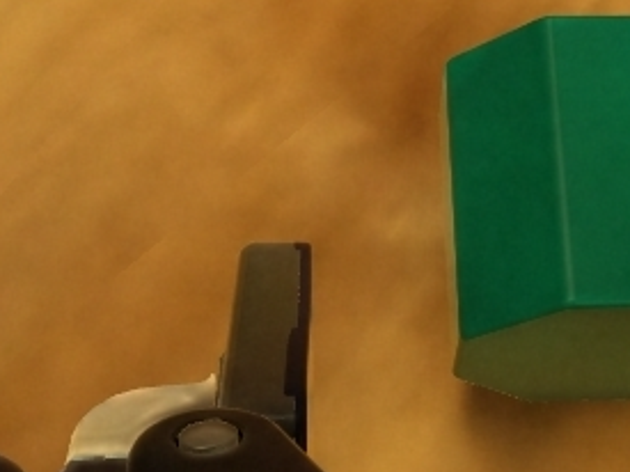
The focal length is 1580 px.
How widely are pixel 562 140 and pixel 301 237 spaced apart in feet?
0.16

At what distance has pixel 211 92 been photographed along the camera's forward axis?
228 millimetres

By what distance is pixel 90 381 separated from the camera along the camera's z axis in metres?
0.21

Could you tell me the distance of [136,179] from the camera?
22.3cm

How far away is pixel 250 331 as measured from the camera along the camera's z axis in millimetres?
140

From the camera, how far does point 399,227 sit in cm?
22.0

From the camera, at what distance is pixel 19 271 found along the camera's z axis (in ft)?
0.71

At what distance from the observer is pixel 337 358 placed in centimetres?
21.3

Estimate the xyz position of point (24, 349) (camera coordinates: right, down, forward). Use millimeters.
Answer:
(-39, 15, 213)

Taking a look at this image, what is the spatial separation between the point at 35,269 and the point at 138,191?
1.8 cm

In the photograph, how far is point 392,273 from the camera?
21.7 cm

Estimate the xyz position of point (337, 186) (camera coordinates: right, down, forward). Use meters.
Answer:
(0.003, -0.007, 0.222)

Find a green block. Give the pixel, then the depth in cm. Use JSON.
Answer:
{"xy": [603, 166], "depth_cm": 18.2}
